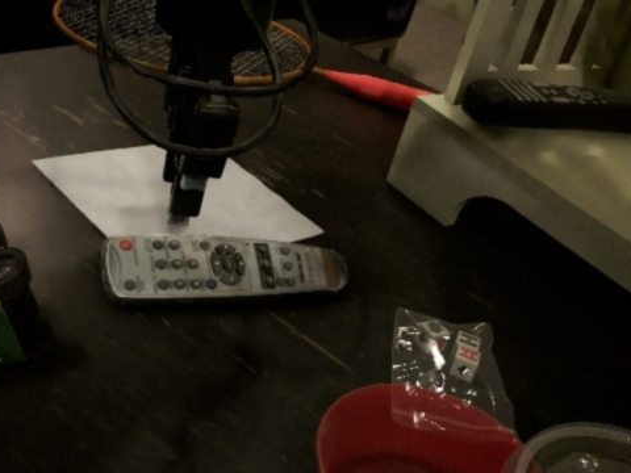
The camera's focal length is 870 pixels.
Query: Check whether the black remote located at (502, 111) lies at a greater depth than the silver remote located at (143, 268).
Result: Yep.
Query: From this vantage point, how far off is the badminton racket located at (364, 87)?
Result: About 956 mm.
Query: Can you estimate how far the badminton racket located at (364, 87) is from the spot at (329, 104)?
Result: About 50 mm.
Query: Not the pixel distance, the real one: how far is the black remote located at (502, 111) from the silver remote located at (143, 268)?
Result: About 340 mm.
Query: Estimate the camera's range to the spot at (26, 347).
Result: About 469 mm.
Query: am i right that the spot at (611, 107) is further from camera than the spot at (329, 104)
Result: Nope.
Query: What is the depth value of the spot at (239, 91)?
Result: About 413 mm.
